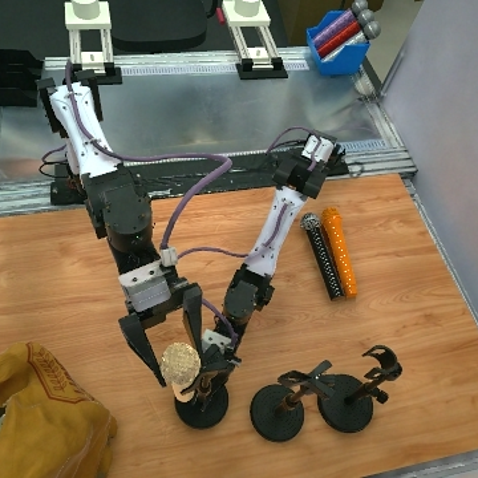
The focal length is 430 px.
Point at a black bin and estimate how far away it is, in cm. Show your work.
Location: (15, 82)
Opposite edges: (10, 71), (10, 105)
Span in the image = 105 - 71 = 34 px
Actual span ≈ 9.7 cm
Depth = focal length × actual span / span in the image = 430 × 9.7 / 34 = 122.7 cm
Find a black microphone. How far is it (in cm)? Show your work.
Location: (310, 218)
Opposite edges: (306, 212), (335, 301)
Span in the image = √((335 - 306)² + (301 - 212)²) = 94 px
Actual span ≈ 23.4 cm
Depth = focal length × actual span / span in the image = 430 × 23.4 / 94 = 107.0 cm
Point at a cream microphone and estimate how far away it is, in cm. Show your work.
Location: (181, 371)
Opposite edges: (159, 366), (196, 375)
Span in the image = √((196 - 159)² + (375 - 366)²) = 38 px
Actual span ≈ 4.6 cm
Depth = focal length × actual span / span in the image = 430 × 4.6 / 38 = 52.1 cm
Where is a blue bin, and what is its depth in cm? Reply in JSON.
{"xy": [355, 55], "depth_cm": 137.1}
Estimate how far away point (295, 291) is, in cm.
101.6
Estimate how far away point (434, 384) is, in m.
0.928
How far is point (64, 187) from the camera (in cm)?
110.0
